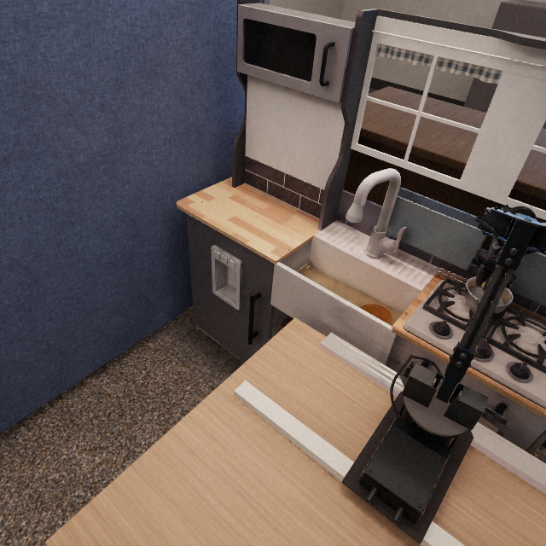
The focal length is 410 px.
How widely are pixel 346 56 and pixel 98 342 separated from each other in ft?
3.46

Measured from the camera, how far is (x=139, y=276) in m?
1.29

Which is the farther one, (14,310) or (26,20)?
(14,310)

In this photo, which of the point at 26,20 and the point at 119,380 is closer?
the point at 26,20

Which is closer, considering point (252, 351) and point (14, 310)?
point (14, 310)

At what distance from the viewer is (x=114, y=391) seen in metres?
1.31

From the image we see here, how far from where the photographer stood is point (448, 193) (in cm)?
109.6

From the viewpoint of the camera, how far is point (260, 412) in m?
0.69

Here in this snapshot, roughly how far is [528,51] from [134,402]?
1.32 meters

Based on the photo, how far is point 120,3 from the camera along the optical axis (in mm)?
871

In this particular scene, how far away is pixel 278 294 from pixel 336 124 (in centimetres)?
45.3

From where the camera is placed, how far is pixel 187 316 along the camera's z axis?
1587 mm

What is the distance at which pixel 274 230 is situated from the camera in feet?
3.72

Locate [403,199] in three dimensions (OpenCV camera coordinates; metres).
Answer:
(0.308, -0.175, 0.973)

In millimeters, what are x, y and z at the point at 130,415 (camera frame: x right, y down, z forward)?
(-436, 436, 1252)

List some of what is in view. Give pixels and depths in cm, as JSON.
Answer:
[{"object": "microwave door", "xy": [316, 67], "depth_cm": 93.7}, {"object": "tap spout", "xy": [383, 219], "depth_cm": 100.8}, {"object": "fridge door", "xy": [218, 258], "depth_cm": 117.5}, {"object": "silver metal pot", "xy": [473, 289], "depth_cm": 94.7}]

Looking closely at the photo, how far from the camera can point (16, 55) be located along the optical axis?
0.77 meters

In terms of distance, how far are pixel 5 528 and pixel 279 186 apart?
3.726ft
